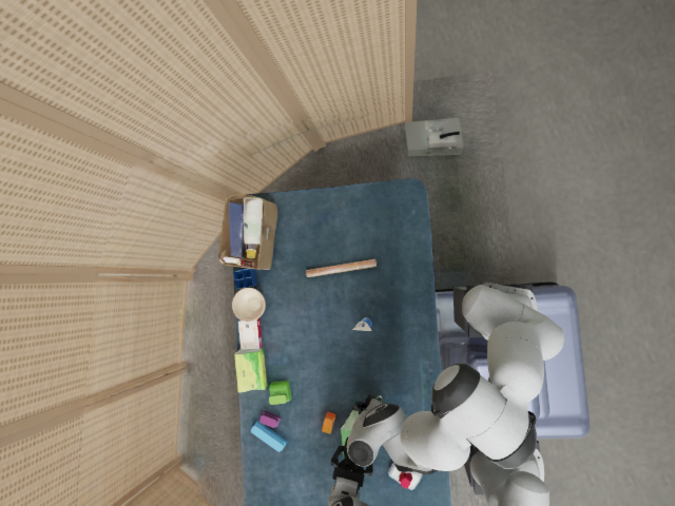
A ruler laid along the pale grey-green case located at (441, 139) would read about 0.27 meters.
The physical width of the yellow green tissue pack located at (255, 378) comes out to 0.10 meters.
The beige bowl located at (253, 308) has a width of 0.12 meters.
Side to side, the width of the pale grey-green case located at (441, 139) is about 0.17 meters.
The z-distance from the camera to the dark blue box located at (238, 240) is 1.44 meters.
